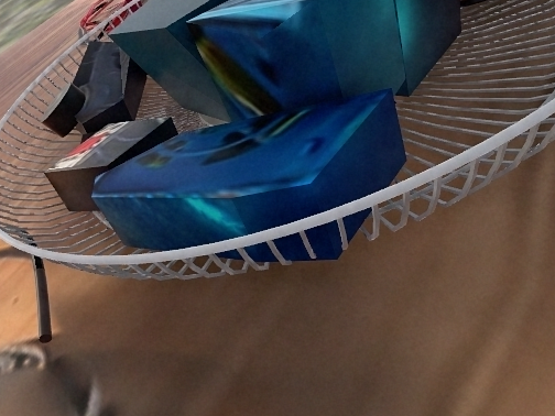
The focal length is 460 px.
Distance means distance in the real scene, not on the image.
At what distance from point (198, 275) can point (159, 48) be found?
12.7 cm

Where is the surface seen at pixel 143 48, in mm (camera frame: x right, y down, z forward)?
(-74, -87, 242)

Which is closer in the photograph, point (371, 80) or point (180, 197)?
point (180, 197)

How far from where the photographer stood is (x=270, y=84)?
186mm

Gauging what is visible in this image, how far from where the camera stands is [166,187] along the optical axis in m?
0.171

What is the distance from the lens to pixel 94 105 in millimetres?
289

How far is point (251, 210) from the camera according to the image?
153mm

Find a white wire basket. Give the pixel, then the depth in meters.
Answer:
(553, 104), 0.136 meters

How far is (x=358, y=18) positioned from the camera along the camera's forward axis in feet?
0.583

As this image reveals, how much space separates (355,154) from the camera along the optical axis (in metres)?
0.159

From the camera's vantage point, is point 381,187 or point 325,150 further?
point 381,187

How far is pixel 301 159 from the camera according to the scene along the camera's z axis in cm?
15.5

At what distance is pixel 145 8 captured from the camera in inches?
10.17

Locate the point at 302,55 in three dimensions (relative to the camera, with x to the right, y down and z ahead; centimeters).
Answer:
(0.7, -5.5, 17.1)

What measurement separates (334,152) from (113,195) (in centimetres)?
9.0

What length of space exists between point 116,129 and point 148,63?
43 millimetres

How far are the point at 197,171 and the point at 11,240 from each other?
3.22 inches

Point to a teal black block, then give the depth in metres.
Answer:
(191,39), 0.206 metres

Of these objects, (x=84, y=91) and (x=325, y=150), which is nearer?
(x=325, y=150)
